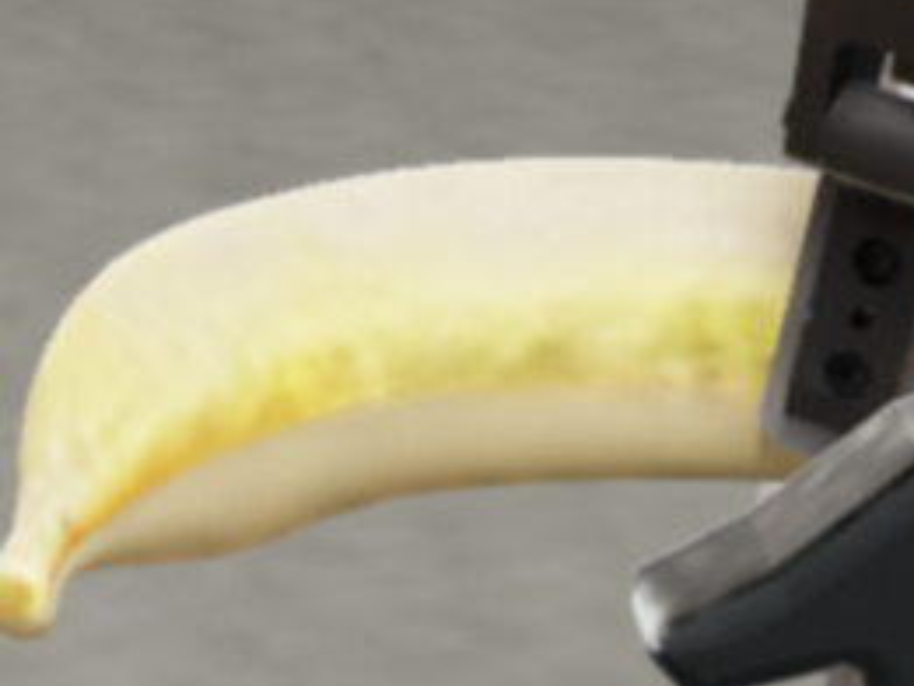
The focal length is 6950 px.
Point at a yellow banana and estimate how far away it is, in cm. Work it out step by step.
Position in the image: (670, 295)
Edge pixels: (362, 175), (428, 493)
Apparent span = √((428 − 362)² + (493 − 175)²) = 325 px
Physical span ≈ 4.3 cm
Distance from the camera = focal length × physical span / apparent span = 6950 × 4.3 / 325 = 92.0 cm
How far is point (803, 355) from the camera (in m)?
0.890
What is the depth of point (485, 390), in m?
0.906
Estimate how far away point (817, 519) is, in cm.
58.5
